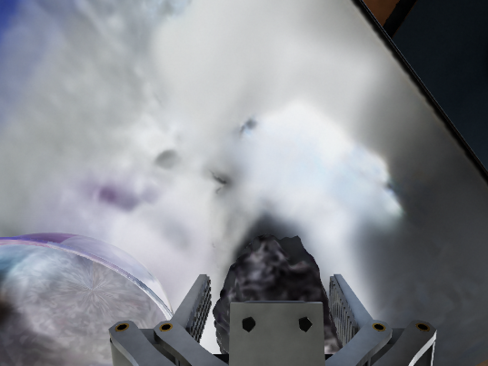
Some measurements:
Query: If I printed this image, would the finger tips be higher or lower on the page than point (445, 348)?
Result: The finger tips are higher in the image.
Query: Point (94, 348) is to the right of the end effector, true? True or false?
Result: false
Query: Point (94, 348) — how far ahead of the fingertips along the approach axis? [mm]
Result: About 43 mm.
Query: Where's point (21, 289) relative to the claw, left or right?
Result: Hmm, left.
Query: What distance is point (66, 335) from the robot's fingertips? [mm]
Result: Approximately 200 mm.
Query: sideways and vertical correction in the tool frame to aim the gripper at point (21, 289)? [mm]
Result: Move 204 mm to the left and 23 mm down.
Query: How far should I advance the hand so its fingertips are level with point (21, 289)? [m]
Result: Estimated 0.032 m.
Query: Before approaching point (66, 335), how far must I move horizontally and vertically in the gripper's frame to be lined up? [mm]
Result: In the end effector's frame, pointing the fingers straight at point (66, 335) calls for a shift of 180 mm to the left and 74 mm down.
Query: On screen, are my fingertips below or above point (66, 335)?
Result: The fingertips appear above point (66, 335) in the photo.
